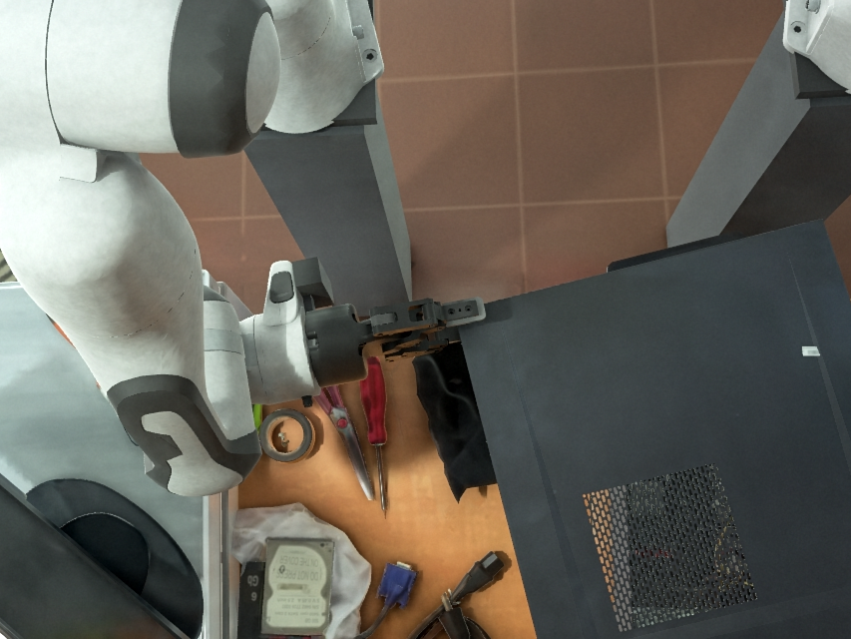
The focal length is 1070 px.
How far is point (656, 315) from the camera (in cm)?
102.0
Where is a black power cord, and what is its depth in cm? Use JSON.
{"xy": [472, 581], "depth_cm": 113.8}
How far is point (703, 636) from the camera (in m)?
0.96
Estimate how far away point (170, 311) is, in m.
0.69
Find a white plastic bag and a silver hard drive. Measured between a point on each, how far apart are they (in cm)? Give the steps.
White plastic bag: at (254, 539), depth ≈ 115.8 cm
Silver hard drive: at (300, 587), depth ≈ 113.9 cm
Gap across the image ≈ 7.0 cm
Depth gap = 115.8 − 113.9 = 1.9 cm
Distance = √(gap across the image² + depth gap²) = √(7.0² + 1.9²) = 7.3 cm
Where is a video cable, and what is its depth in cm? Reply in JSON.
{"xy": [389, 587], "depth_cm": 114.7}
